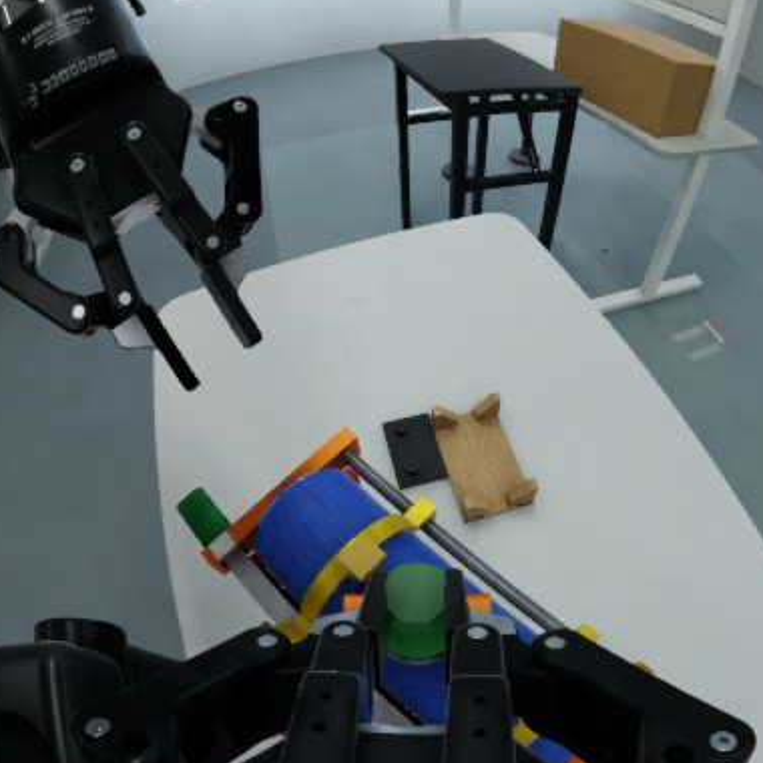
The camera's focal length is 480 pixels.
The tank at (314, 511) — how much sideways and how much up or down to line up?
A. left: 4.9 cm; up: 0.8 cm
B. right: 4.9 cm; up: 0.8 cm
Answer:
A.
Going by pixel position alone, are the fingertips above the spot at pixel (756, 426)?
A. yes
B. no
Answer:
B.
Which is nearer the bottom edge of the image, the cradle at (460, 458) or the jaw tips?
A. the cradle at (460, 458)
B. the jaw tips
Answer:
B.
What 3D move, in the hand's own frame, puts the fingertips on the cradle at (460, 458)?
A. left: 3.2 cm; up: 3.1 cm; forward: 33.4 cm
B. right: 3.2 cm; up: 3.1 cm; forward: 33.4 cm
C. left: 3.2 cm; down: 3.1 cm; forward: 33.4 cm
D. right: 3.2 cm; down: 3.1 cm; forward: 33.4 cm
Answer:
D.
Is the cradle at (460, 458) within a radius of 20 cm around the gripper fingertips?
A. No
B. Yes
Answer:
A.
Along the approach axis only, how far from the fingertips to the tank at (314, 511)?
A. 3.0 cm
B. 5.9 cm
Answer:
B.
